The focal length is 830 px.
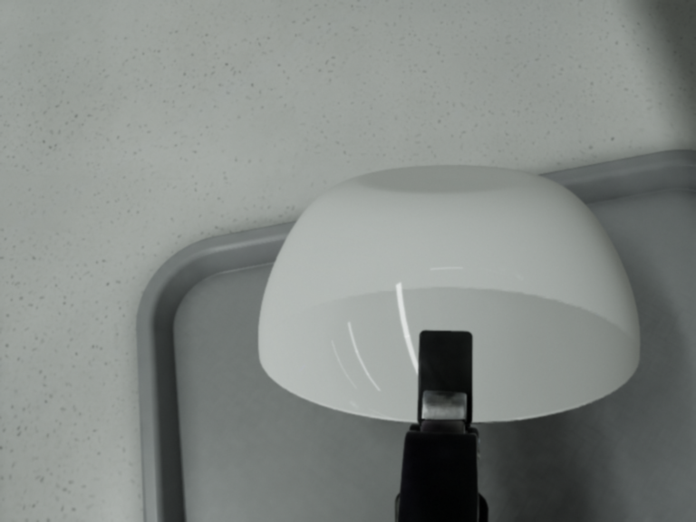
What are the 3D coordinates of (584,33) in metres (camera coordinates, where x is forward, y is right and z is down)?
(0.621, 0.177, -0.170)

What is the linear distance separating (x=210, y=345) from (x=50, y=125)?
23.3 cm

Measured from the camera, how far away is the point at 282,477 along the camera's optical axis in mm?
497

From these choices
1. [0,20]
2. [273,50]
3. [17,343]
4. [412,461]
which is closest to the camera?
[412,461]

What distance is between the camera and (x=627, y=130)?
58.0 centimetres

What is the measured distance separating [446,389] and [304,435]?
194 mm

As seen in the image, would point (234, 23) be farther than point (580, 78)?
Yes

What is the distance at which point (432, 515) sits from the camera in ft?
0.92

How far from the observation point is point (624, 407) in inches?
19.41

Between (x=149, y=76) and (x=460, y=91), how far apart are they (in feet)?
0.79

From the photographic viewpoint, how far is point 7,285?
57.9cm

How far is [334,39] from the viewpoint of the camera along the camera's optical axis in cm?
64.4

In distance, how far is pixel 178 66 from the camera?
0.65 metres

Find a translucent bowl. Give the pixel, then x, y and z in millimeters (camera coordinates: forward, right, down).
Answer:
(314, 331), at (372, -15, 31)

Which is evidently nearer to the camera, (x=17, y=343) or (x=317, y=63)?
(x=17, y=343)

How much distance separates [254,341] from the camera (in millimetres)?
537

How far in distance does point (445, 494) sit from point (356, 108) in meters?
0.38

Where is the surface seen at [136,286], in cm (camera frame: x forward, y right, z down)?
(56.8, -14.5, 1.8)
